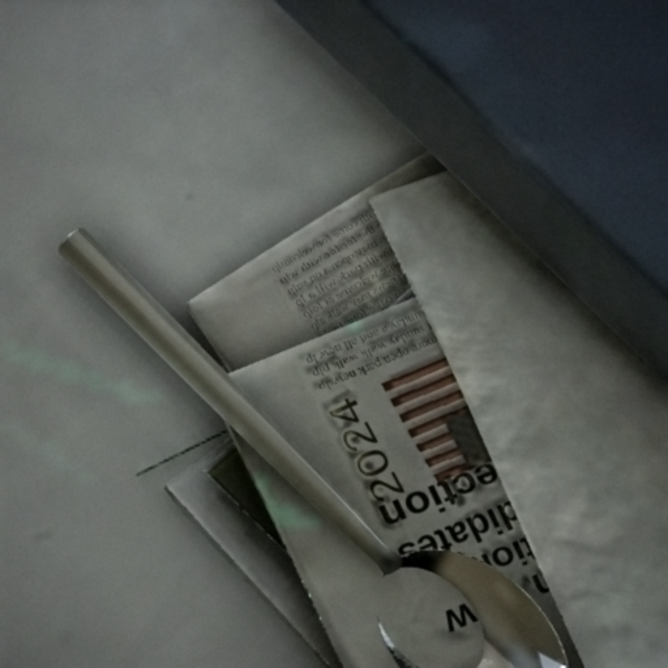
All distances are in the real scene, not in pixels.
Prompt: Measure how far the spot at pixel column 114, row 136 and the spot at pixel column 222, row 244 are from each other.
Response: 0.04 m

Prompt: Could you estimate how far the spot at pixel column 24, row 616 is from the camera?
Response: 0.57 m

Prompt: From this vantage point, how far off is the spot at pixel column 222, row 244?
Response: 0.61 m

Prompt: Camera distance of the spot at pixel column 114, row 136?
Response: 0.62 m

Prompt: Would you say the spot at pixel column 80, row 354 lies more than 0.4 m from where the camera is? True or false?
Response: True

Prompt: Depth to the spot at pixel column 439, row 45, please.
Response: 0.57 m

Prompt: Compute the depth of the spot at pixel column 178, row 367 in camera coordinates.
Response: 0.58 m

